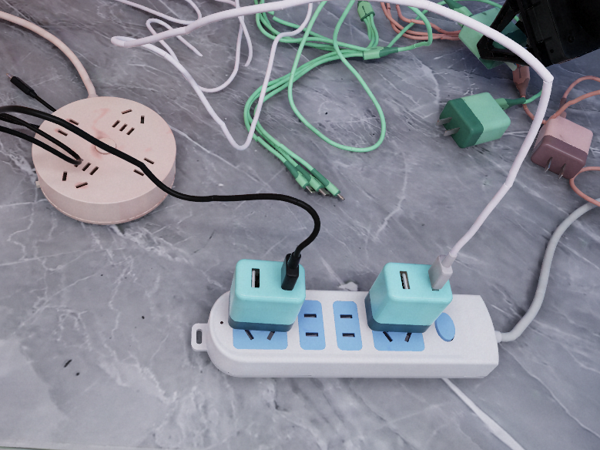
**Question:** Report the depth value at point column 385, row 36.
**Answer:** about 23.5 inches

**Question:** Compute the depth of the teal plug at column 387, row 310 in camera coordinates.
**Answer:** about 13.9 inches

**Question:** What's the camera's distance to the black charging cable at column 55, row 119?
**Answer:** about 10.1 inches

